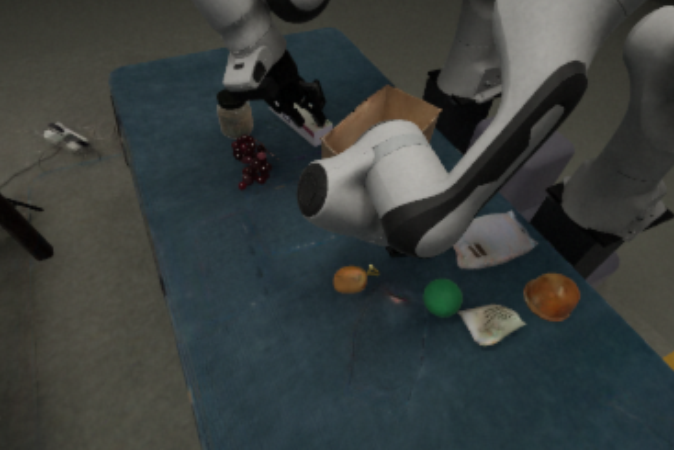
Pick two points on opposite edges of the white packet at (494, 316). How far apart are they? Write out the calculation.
Physical span ≈ 8.0 cm
Edges: (470, 331), (509, 308)
Apparent span = sqrt((509 - 470)^2 + (331 - 308)^2) = 45 px
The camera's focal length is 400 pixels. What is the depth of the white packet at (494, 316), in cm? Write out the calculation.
Depth = focal length * physical span / apparent span = 400 * 8.0 / 45 = 71.1 cm
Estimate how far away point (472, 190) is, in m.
0.41
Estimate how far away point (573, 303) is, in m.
0.68
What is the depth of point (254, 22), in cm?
60.8
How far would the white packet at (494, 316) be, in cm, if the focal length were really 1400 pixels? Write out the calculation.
Depth = focal length * physical span / apparent span = 1400 * 8.0 / 45 = 248.9 cm
